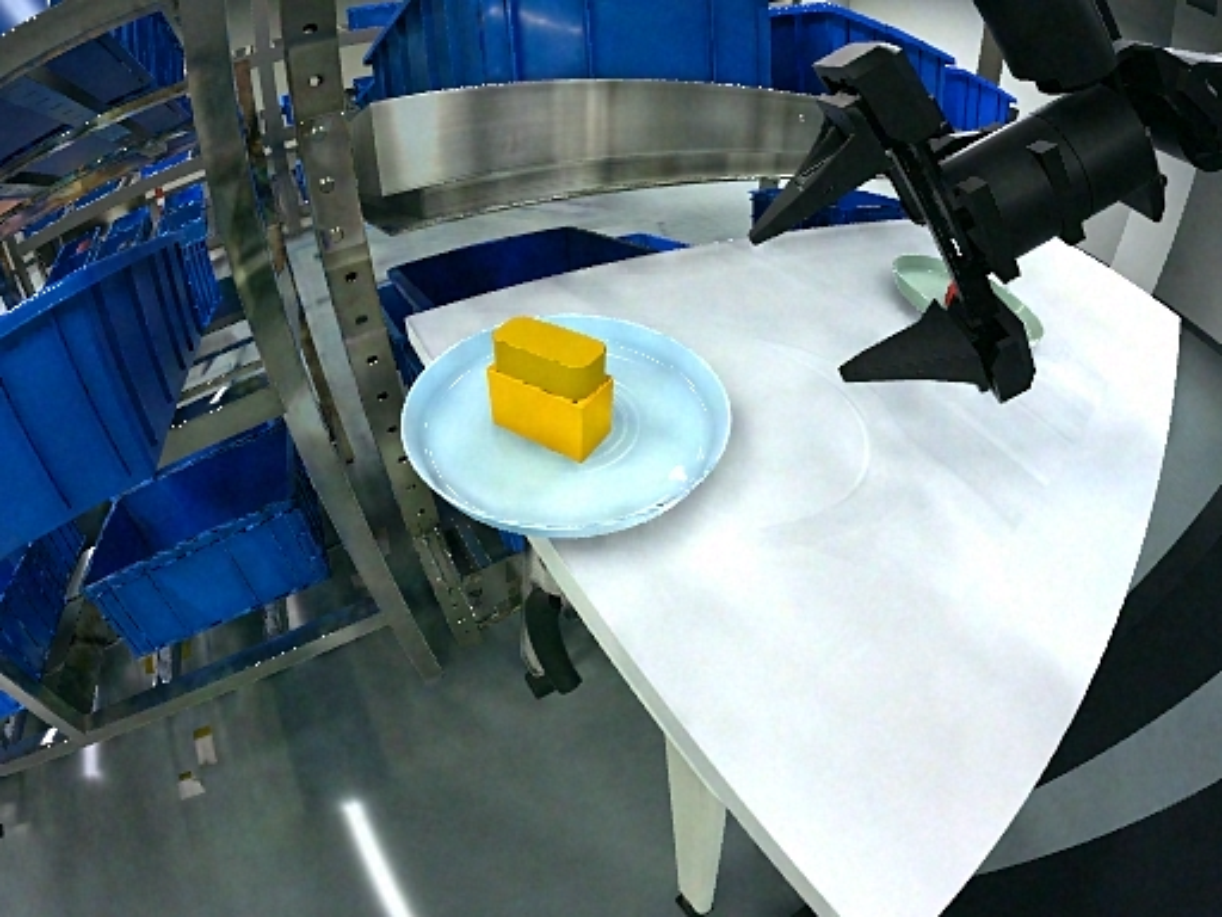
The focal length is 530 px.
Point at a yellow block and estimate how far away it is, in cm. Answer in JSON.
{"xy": [571, 399], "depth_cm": 25.8}
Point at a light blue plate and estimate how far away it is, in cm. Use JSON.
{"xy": [690, 411], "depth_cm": 31.6}
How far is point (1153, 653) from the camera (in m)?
0.38
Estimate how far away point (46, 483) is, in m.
0.25
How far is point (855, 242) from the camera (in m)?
0.59
